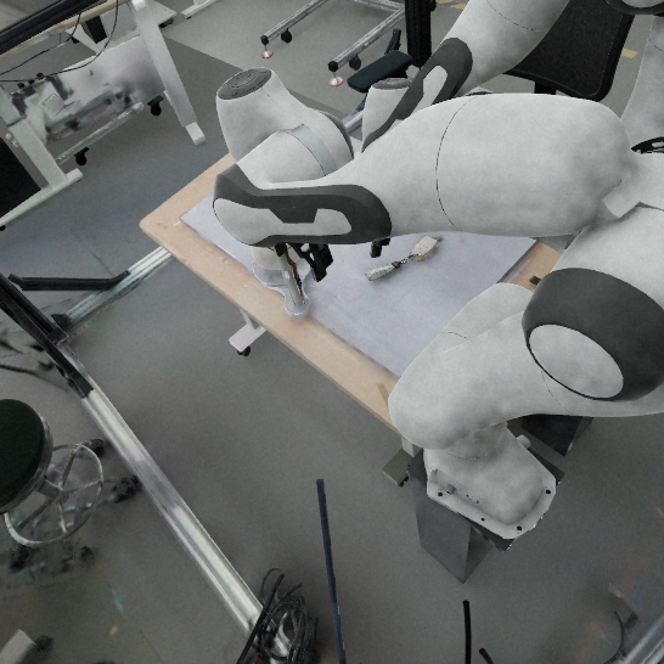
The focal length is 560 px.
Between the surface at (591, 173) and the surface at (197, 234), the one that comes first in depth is the surface at (591, 173).
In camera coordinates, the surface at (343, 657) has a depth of 616 mm.
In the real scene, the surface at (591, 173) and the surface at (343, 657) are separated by 547 mm, point to point.
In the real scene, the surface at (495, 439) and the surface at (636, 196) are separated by 505 mm, point to point.
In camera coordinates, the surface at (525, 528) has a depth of 909 mm.
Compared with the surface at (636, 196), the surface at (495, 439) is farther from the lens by 438 mm.
